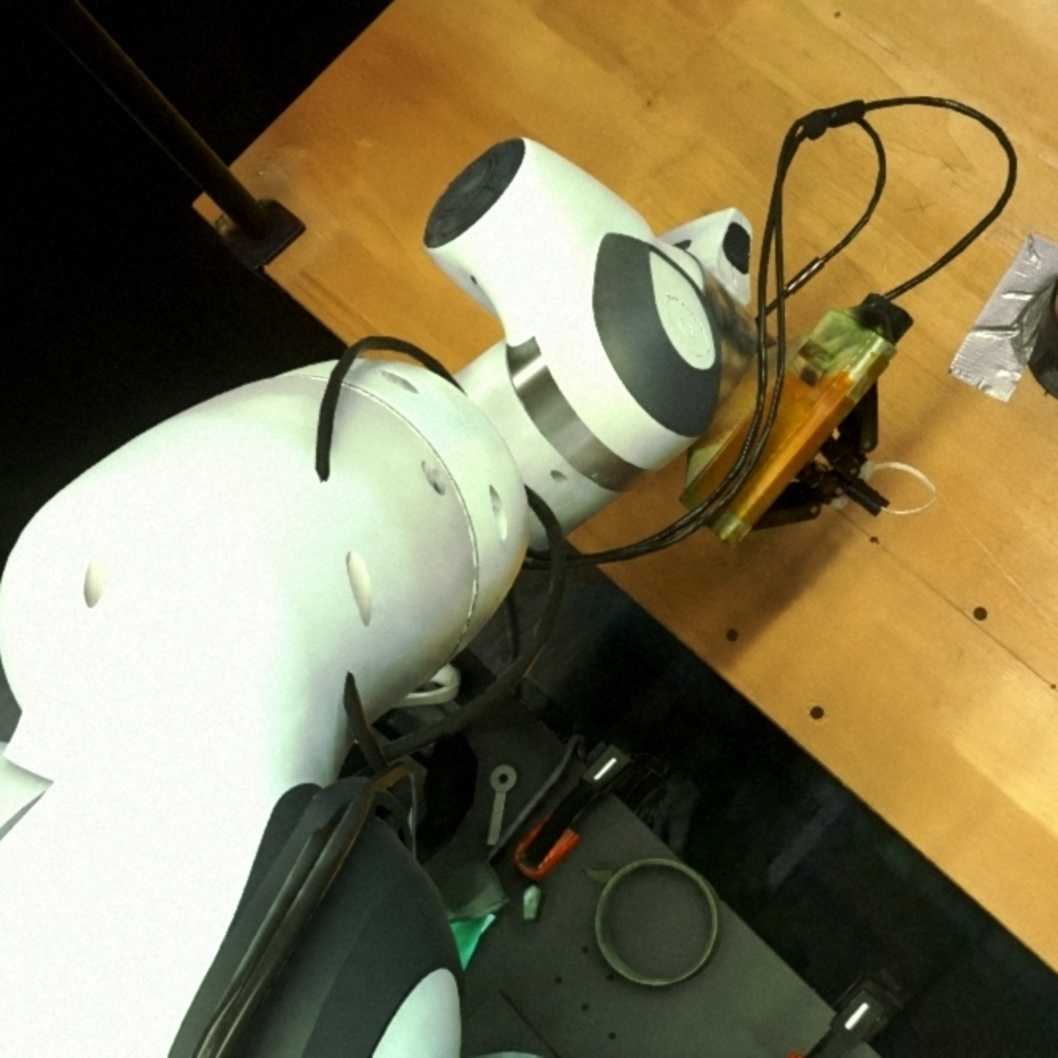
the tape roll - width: 8.5 centimeters
